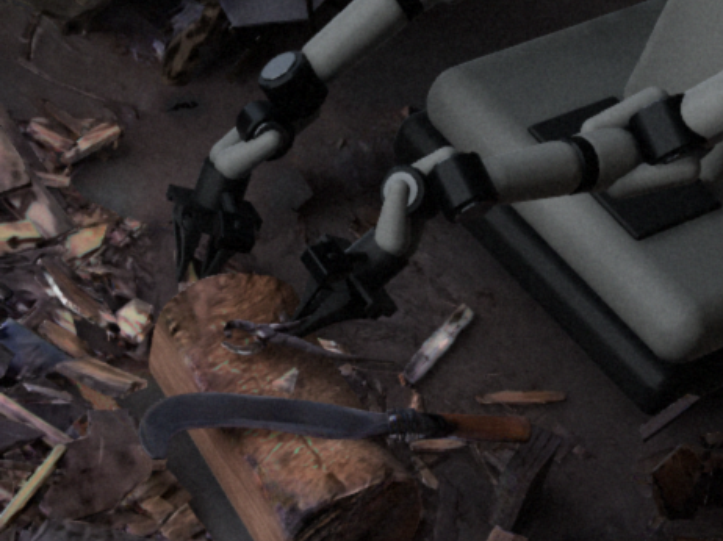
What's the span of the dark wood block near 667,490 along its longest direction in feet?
about 0.2 ft

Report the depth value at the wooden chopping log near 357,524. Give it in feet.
about 14.1 ft

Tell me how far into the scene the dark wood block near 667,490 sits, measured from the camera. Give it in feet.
about 14.9 ft

